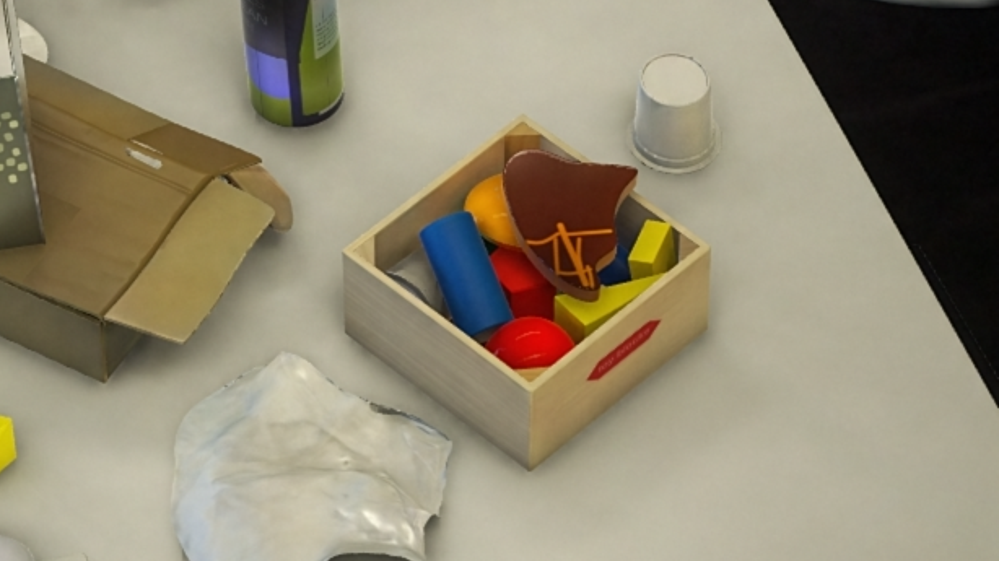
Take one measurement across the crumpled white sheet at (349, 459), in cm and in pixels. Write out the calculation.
True size ≈ 14.0 cm
Edges: (172, 489), (451, 443)
Size in pixels = sqrt((451 - 172)^2 + (489 - 443)^2) = 283 px
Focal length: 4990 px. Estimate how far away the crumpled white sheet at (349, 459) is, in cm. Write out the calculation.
Depth = focal length * true size / size in pixels = 4990 * 14.0 / 283 = 246.9 cm
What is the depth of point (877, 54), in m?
3.700
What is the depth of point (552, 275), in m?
2.461
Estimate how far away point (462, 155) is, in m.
2.611
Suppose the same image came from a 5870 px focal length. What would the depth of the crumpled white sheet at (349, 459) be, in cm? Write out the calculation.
Depth = focal length * true size / size in pixels = 5870 * 14.0 / 283 = 290.4 cm
